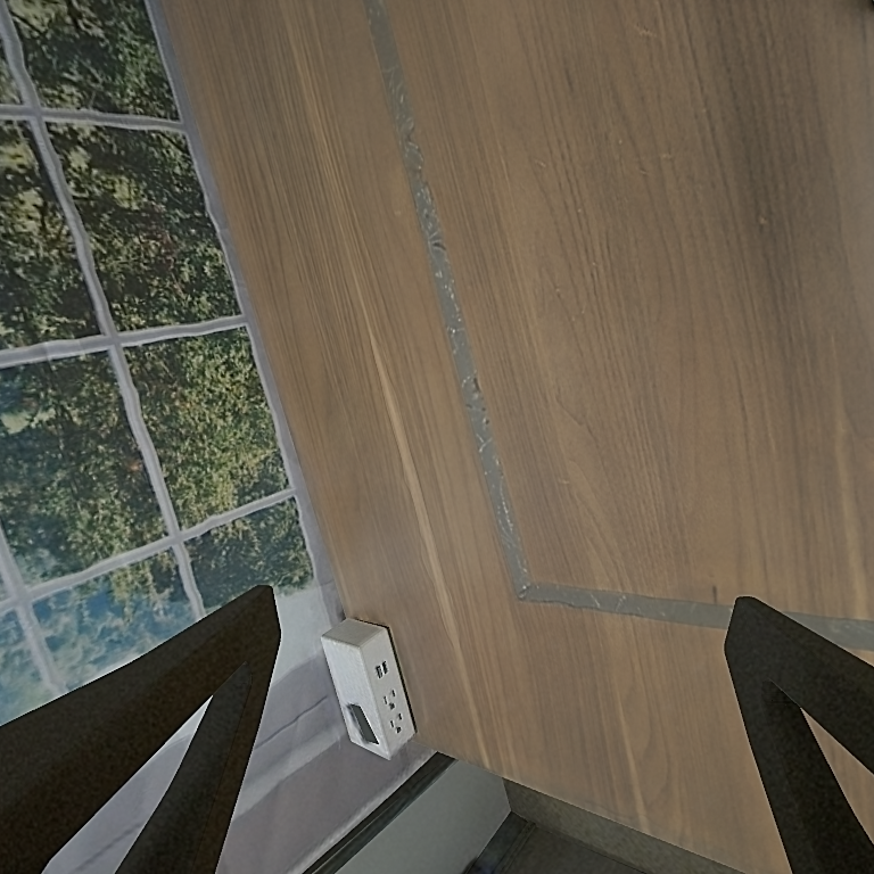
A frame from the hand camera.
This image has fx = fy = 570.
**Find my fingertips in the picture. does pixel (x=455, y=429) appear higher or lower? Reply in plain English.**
Pixel (x=455, y=429) is higher in the picture.

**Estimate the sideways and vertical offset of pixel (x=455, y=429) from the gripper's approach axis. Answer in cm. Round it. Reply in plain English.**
To center pixel (x=455, y=429) on the tool axis, the gripper moves 2 centimeters to the left and 13 centimeters down.

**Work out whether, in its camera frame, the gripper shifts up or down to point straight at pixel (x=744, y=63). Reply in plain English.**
As shown by the wrist cam, the gripper reaches pixel (x=744, y=63) in aim by moving up.

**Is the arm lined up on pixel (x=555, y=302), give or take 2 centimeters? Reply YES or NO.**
NO

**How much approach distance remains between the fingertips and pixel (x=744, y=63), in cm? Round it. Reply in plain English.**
For the fingertips to be even with pixel (x=744, y=63), the arm must advance 27 centimeters.

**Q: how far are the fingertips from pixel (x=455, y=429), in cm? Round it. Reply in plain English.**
From the end effector fingertips to pixel (x=455, y=429) it is 38 centimeters.

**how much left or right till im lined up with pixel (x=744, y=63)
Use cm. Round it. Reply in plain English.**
The horizontal offset in the image from the tool tip to pixel (x=744, y=63) is 13 centimeters to the right.

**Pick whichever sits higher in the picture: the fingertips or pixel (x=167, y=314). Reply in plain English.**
In the picture, pixel (x=167, y=314) appears higher than the fingertips.

